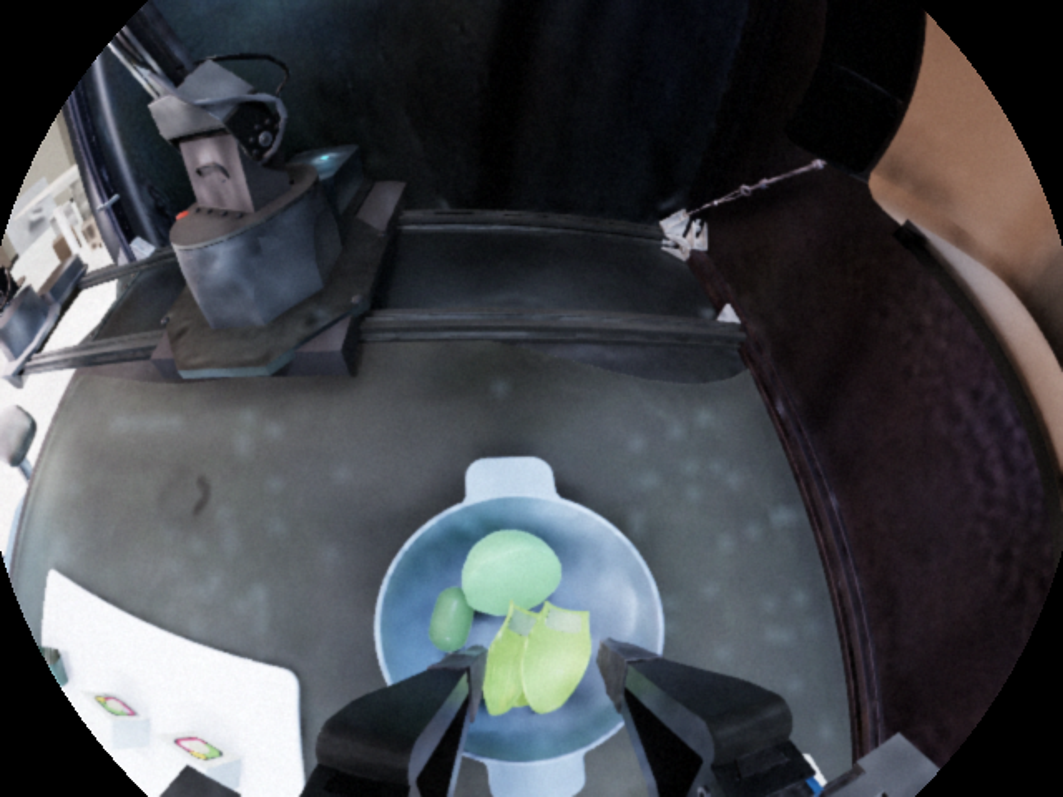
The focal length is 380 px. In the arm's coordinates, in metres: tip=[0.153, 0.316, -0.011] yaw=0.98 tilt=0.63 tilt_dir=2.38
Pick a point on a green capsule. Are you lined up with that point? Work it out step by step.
Green capsule: pixel (444, 628)
Where the gripper would land if lowered vertically: (530, 645)
Gap right in the image ≈ -0.040 m
Gap up in the image ≈ 0.008 m
Image right, in the arm's axes = (cos(yaw), sin(yaw)) = (cos(0.98), sin(0.98)) = (0.557, 0.830)
Image up, in the arm's axes = (-sin(yaw), cos(yaw)) = (-0.830, 0.557)
Move = gap right * image right + gap up * image up = -0.040 * (0.557, 0.830) + 0.008 * (-0.830, 0.557) = (-0.029, -0.029) m
Target = tip + move = (0.153, 0.316) + (-0.029, -0.029) = (0.124, 0.287) m
Distance to move = sqrt((-0.029)^2 + (-0.029)^2) = 0.041 m
Lined up (within 0.02 m)? 0.041 >= 0.02, so no
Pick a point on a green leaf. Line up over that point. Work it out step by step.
Green leaf: pixel (547, 648)
Where the gripper would land if lowered vertically: (530, 645)
Gap right in the image ≈ 0.009 m
Gap up in the image ≈ -0.001 m
Image right, in the arm's axes = (cos(yaw), sin(yaw)) = (cos(0.98), sin(0.98)) = (0.557, 0.830)
Image up, in the arm's axes = (-sin(yaw), cos(yaw)) = (-0.830, 0.557)
Move = gap right * image right + gap up * image up = 0.009 * (0.557, 0.830) + (-0.001) * (-0.830, 0.557) = (0.006, 0.007) m
Target = tip + move = (0.153, 0.316) + (0.006, 0.007) = (0.159, 0.323) m
Distance to move = sqrt(0.006^2 + 0.007^2) = 0.009 m
Lined up before the move (within 0.02 m)? 0.009 < 0.02, so yes
